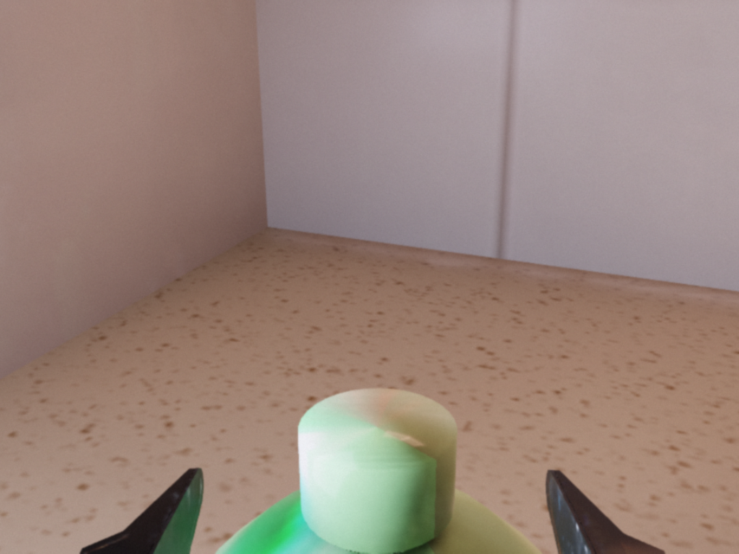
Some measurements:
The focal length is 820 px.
From where the picture was taken, point 687,77 is about 30.3 inches away.
Point 416,112 lies at roughly 35.0 inches from the camera.
The distance between the lens and point 543,54 is 32.0 inches.
Seen from the camera, point 164,218 lies at a depth of 32.3 inches.
Relative to the camera, point 573,384 sits at a depth of 25.2 inches.
The camera depth at point 605,5 is 30.6 inches.
Taking depth into account, point 416,112 and point 164,218 are 11.5 inches apart.
